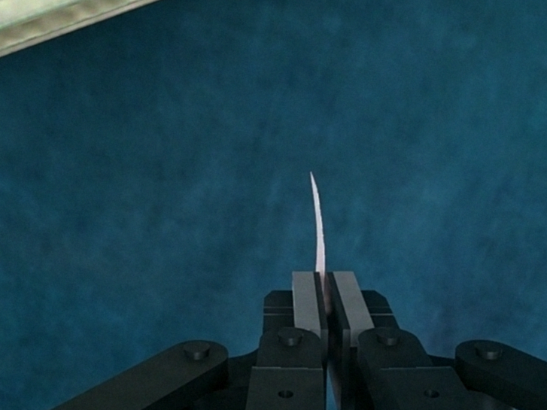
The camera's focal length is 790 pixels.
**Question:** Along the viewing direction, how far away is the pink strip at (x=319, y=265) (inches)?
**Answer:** 8 in, roughly.

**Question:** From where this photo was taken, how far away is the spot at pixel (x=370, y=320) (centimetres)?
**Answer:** Maybe 17 cm.

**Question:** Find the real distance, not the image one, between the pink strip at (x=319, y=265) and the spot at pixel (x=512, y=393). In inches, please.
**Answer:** About 3 in, straight-line.

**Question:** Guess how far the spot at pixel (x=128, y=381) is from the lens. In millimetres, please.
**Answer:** It's roughly 139 mm from the lens.

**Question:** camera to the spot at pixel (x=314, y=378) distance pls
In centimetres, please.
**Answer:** 13 cm.

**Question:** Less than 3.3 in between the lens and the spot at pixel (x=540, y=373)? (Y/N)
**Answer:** N

